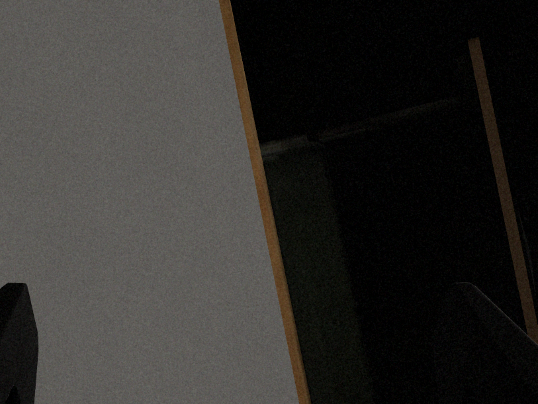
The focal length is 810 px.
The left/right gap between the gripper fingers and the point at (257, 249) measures 34 mm right.
